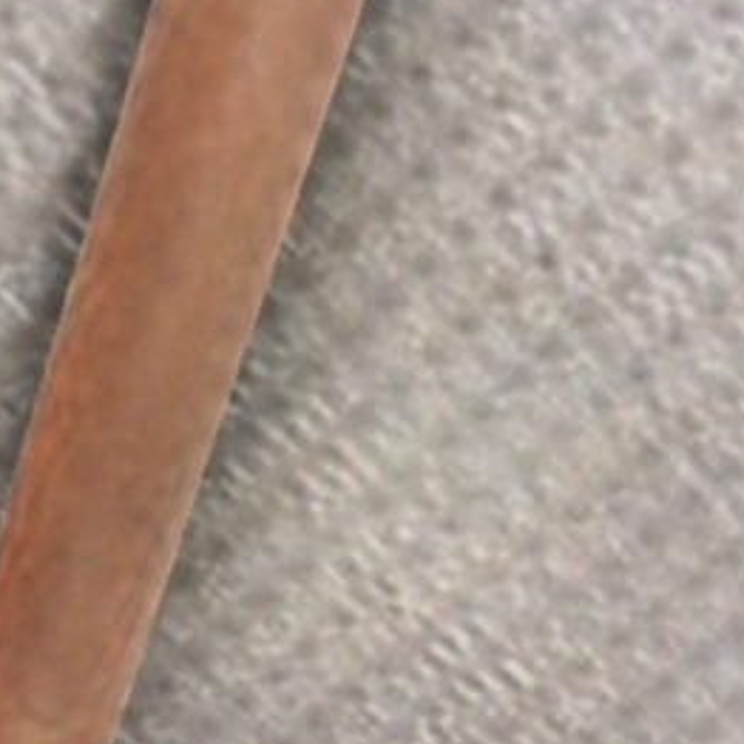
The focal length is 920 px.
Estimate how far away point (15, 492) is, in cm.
12.7
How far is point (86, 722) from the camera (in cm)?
13.2
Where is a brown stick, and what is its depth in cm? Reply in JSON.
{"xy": [237, 24], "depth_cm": 10.8}
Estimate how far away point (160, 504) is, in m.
0.125
